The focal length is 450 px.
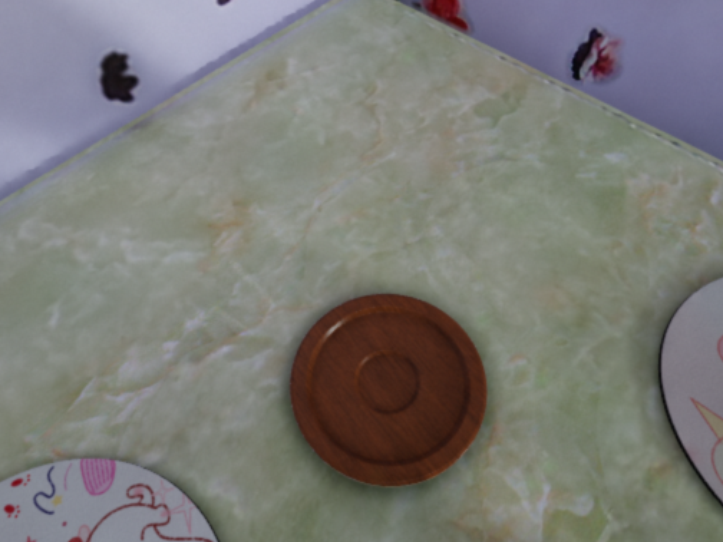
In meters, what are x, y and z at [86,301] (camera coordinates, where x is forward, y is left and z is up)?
(0.293, 0.185, -0.021)

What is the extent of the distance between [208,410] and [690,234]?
0.33 metres

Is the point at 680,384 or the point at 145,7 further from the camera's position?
the point at 145,7

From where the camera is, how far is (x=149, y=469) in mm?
238

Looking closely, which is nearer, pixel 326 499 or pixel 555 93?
pixel 326 499

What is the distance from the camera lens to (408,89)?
395mm

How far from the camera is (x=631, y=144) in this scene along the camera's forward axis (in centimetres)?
35.4

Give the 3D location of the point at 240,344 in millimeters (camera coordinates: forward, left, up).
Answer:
(275, 76, -47)

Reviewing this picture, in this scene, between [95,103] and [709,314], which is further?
[95,103]

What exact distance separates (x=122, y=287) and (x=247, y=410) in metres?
0.13

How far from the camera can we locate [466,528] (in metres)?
0.22

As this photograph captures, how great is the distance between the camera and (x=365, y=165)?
1.149ft

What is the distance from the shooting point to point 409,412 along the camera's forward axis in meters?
0.24

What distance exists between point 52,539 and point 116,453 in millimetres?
47

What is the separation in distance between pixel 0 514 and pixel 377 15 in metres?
0.49

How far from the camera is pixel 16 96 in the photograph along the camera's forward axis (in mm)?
328

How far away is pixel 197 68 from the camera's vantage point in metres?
0.42
